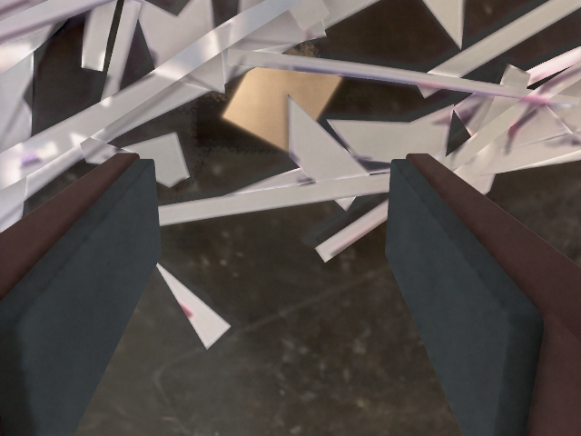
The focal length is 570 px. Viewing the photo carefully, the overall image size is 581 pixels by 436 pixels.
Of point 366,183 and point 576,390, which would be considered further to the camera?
point 366,183

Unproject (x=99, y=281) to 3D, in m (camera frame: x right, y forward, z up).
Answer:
(-0.024, 0.073, -0.008)

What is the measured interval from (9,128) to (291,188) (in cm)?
9.9

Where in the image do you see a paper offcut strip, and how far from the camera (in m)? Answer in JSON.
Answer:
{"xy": [32, 155], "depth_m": 0.193}

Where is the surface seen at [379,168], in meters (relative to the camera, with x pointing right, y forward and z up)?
(0.031, 0.201, 0.017)

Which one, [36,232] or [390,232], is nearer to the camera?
[36,232]

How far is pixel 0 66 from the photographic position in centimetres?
18.9

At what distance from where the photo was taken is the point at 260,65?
190mm

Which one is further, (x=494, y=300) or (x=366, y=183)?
(x=366, y=183)

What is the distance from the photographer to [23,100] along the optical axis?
19.4 centimetres

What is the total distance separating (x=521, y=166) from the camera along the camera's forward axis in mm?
200

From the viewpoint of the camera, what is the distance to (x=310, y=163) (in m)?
0.20

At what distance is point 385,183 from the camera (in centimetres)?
20.2

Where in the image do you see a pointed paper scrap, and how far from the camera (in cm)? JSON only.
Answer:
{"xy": [188, 302], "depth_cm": 21.2}

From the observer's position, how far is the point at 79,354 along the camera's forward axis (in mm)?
66

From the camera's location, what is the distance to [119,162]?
99mm

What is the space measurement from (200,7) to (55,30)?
0.156 ft

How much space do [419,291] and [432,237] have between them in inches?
0.42

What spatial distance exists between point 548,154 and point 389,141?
0.06m
